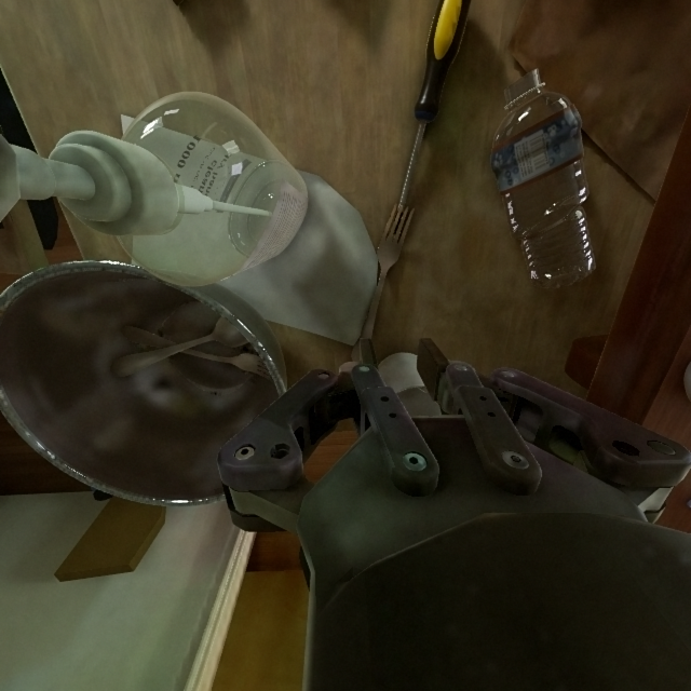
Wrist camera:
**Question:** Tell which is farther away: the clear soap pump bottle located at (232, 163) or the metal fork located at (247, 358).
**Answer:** the metal fork

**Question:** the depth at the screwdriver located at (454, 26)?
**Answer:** 21.8 cm

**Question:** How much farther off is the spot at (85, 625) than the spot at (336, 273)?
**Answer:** 83.7 cm

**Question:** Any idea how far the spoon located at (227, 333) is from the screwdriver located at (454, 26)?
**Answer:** 35.3 cm

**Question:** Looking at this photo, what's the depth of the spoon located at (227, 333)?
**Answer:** 33.1 cm

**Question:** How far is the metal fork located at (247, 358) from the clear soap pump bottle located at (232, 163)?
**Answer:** 24.8 cm

